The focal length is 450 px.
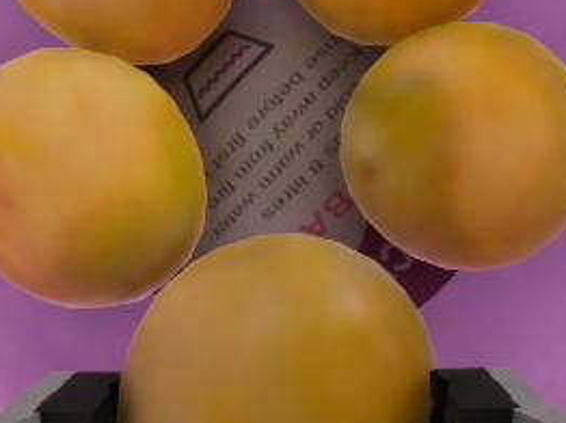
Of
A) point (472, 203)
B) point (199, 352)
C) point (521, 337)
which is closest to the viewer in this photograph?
point (199, 352)

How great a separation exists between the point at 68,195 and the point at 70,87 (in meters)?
0.02

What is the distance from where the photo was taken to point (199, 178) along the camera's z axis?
121mm

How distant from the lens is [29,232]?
0.330ft

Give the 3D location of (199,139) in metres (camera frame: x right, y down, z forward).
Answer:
(-0.027, -0.024, 0.154)

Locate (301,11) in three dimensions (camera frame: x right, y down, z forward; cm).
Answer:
(0.7, -6.6, 15.5)

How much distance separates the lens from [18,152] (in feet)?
0.33

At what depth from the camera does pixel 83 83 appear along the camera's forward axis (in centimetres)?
10.5

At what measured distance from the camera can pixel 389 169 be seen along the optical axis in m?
0.10

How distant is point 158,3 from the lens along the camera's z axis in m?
0.11

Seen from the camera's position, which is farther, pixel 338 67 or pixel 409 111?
pixel 338 67

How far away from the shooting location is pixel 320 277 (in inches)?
3.18

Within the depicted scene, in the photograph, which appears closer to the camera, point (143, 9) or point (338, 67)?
point (143, 9)

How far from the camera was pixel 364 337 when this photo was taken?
0.08m

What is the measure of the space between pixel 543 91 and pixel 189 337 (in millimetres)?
90

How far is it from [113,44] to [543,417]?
4.82 inches

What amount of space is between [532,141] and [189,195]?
8.0 cm
